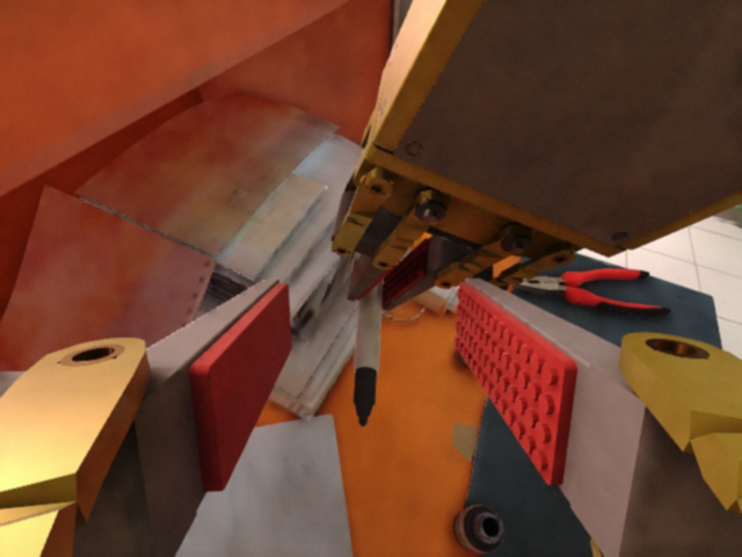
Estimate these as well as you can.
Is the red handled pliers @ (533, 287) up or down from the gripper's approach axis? down
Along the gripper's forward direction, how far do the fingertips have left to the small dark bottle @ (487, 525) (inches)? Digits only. 3.2
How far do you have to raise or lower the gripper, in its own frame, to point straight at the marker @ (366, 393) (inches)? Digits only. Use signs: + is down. +2.2
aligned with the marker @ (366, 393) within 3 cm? no
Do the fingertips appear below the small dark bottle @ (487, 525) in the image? no
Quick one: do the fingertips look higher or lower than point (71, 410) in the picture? higher
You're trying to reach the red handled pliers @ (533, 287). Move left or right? right
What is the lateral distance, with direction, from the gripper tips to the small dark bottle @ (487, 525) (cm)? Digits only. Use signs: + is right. +7.8
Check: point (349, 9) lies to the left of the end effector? yes
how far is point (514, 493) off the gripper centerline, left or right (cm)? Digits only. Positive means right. +11.4
